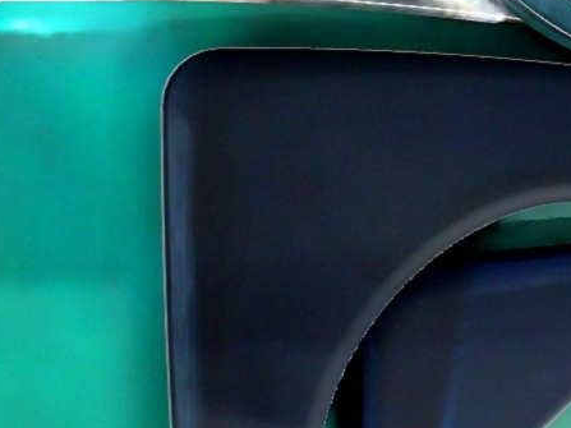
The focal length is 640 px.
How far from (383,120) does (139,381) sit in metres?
0.125

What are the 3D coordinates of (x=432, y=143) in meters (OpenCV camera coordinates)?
(0.045, -0.022, 0.195)

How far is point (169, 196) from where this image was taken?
0.191 m

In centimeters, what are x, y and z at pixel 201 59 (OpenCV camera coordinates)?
(-2.5, -4.7, 18.9)

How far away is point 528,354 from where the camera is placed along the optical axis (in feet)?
0.733

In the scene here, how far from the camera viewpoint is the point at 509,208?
7.73 inches

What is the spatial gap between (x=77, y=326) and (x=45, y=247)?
30 millimetres

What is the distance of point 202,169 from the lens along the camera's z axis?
0.625ft

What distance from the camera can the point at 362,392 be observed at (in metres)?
0.217

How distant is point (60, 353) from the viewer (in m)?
0.216

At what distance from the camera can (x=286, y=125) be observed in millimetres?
191

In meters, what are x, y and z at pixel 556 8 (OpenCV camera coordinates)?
(0.094, -0.072, 0.203)

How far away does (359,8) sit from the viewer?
0.707 ft

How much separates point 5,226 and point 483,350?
0.573 feet

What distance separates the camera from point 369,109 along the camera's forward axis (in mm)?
193

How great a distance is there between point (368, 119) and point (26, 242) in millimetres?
122
